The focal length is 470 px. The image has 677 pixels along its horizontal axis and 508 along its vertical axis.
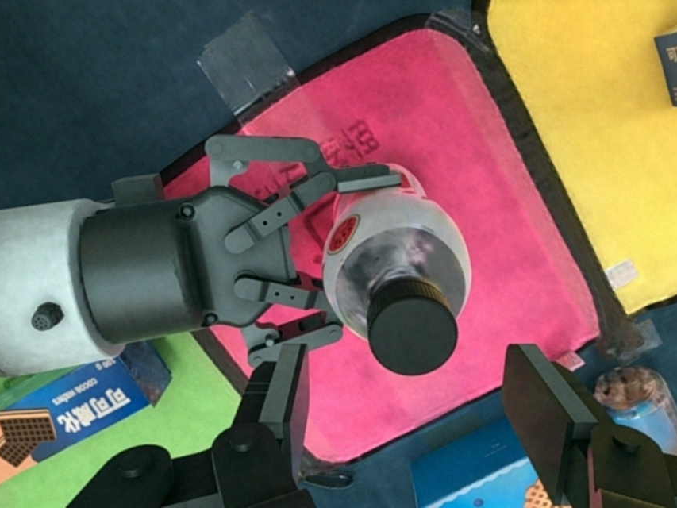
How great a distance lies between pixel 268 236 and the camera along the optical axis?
0.259m

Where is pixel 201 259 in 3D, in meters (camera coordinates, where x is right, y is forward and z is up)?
(-0.074, 0.256, -0.003)

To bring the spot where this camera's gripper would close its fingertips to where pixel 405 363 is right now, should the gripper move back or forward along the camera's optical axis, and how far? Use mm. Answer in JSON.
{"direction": "forward", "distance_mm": 23}

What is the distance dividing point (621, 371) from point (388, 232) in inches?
12.50

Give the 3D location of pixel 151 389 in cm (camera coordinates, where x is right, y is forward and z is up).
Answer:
(-14.4, 36.4, -10.5)

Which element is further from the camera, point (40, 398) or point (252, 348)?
point (40, 398)

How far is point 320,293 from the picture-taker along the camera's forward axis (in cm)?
27.3

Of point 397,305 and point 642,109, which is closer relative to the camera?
point 397,305

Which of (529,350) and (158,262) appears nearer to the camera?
(529,350)

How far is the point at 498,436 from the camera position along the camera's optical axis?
400 millimetres

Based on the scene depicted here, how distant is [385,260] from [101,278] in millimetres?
139

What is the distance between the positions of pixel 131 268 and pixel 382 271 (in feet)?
0.416

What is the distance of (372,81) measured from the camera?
331 millimetres

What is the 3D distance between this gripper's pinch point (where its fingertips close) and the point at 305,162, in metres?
0.150

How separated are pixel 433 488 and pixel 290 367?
33.8cm

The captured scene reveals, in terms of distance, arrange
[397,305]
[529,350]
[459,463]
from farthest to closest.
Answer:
[459,463] → [397,305] → [529,350]

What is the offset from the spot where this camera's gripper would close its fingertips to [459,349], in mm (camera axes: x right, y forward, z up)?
(84, 261, -46)

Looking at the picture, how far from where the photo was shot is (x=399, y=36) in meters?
0.321

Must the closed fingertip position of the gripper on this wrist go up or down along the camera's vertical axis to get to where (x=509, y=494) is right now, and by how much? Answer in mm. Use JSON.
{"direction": "down", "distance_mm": 162}

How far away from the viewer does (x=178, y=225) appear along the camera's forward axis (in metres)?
0.238

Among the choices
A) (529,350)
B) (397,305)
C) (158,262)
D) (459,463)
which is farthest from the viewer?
(459,463)

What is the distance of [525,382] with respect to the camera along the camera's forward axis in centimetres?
11.8

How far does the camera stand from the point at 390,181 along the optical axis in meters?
0.263

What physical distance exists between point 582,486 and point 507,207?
287 millimetres

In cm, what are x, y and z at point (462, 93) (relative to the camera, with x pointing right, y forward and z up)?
(8.9, 33.1, 11.5)

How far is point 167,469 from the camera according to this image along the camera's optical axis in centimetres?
8.4

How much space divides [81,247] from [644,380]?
0.407m
